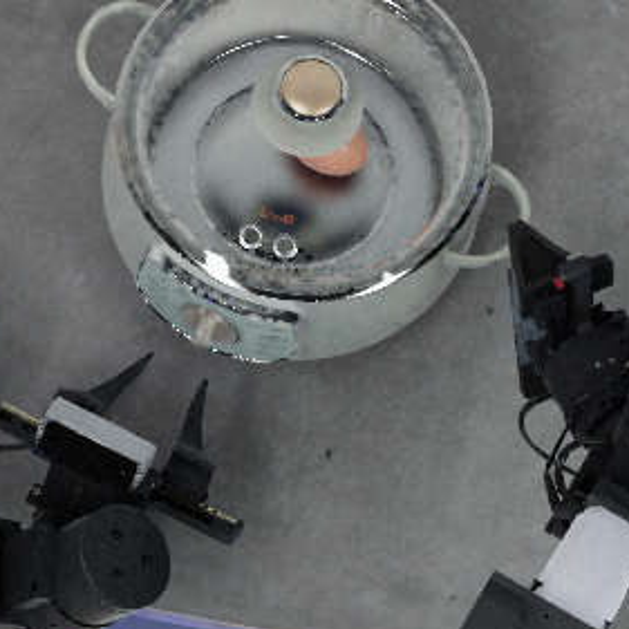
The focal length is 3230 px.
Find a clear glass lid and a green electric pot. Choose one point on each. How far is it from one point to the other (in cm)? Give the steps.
Clear glass lid: at (236, 162), depth: about 199.0 cm
Green electric pot: at (213, 314), depth: about 201.7 cm
Difference in the image plane: about 9.4 cm
Depth difference = 201.7 - 199.0 = 2.7 cm
Straight-line distance = sqrt(difference in the image plane^2 + depth difference^2) = sqrt(9.4^2 + 2.7^2) = 9.8 cm
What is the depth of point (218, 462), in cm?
209.7
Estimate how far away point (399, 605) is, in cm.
207.0
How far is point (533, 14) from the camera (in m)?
2.20
